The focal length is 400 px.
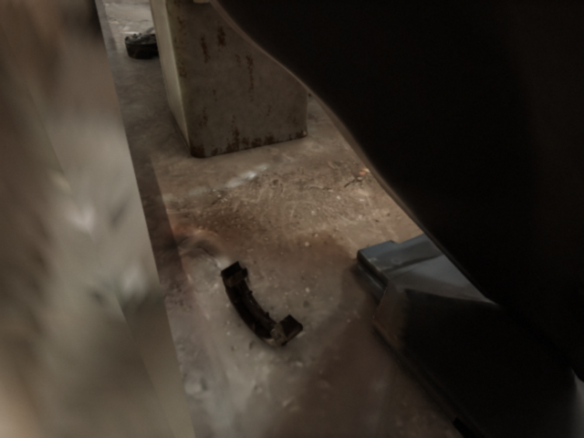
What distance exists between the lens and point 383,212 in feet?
2.010

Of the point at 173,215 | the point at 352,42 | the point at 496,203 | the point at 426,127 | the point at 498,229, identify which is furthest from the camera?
the point at 173,215

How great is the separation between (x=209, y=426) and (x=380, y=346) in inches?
7.56

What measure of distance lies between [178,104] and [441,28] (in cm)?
61.9

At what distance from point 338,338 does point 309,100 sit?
0.649 metres

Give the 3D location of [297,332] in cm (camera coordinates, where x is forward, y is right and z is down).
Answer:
(38.9, 0.5, 11.2)

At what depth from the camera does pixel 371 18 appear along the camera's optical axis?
0.211 meters

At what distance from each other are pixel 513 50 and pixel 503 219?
0.608ft

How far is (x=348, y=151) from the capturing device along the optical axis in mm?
754

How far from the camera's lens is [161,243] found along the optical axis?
552 mm

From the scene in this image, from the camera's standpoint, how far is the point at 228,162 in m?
0.718

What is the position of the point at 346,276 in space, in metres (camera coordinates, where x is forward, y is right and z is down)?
(0.508, 0.070, 0.075)

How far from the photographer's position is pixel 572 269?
316 millimetres

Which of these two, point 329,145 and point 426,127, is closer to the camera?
point 426,127

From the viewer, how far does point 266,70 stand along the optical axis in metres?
0.681

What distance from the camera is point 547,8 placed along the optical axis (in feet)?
0.489

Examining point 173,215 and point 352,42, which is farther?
point 173,215

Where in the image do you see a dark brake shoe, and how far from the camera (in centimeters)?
(274, 333), 40.9 centimeters
